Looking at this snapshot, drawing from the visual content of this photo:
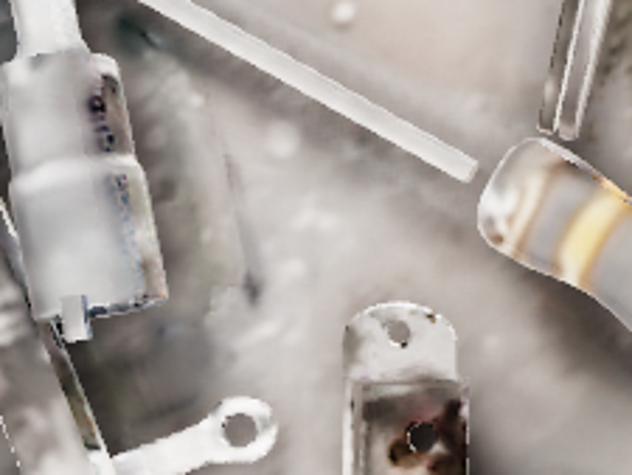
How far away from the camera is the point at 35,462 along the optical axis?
26.6 cm

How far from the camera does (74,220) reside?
25.8cm

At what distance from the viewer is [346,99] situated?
263 mm

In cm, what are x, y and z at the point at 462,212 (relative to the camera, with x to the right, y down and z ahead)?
(3.3, -0.6, 27.1)

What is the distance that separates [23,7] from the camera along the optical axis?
0.894 feet

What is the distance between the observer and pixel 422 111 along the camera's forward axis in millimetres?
275

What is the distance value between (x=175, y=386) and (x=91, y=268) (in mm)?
38

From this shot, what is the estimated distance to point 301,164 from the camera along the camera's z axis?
0.279 metres

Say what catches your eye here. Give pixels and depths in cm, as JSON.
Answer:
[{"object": "metal rod", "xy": [582, 32], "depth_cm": 23.9}]

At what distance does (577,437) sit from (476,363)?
0.028 metres

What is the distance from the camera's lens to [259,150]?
28.1cm

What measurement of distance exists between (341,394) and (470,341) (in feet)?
0.104

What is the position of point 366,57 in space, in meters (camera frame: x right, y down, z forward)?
(0.012, -0.040, 0.278)

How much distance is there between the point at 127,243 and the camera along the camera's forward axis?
0.855 feet
